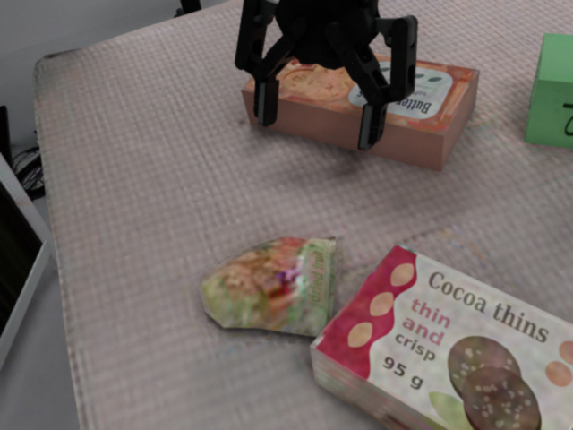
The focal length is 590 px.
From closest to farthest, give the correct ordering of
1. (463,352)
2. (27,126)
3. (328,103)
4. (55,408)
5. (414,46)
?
1. (463,352)
2. (414,46)
3. (328,103)
4. (55,408)
5. (27,126)

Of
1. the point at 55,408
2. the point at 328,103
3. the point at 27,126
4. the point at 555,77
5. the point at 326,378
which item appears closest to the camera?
the point at 326,378

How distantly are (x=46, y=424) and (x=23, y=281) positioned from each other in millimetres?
310

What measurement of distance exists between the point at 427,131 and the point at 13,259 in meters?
1.059

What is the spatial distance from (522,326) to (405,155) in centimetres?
20.8

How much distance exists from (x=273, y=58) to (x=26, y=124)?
1.626 meters

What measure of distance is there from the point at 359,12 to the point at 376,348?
0.240 m

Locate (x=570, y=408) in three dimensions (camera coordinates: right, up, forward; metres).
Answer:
(0.155, -0.106, 0.324)

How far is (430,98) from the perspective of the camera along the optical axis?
51.9 centimetres

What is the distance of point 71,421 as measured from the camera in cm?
118.7

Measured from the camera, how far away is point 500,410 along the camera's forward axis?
1.077ft

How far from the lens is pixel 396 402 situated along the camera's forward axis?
0.344 meters

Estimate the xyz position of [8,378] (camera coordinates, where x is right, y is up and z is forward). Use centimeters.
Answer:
(-59.5, -35.0, 127.0)

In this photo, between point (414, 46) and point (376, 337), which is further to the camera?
point (414, 46)

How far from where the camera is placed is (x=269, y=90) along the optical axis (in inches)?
19.56

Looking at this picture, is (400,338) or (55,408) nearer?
(400,338)

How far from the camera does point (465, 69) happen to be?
0.540m

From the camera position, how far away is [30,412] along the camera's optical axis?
1210mm

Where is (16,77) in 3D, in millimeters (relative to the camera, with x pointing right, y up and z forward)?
(-937, 477, 2059)

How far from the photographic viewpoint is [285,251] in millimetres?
458

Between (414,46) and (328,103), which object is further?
(328,103)

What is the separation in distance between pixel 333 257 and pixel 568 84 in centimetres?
23.5

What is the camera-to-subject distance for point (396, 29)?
1.387 ft
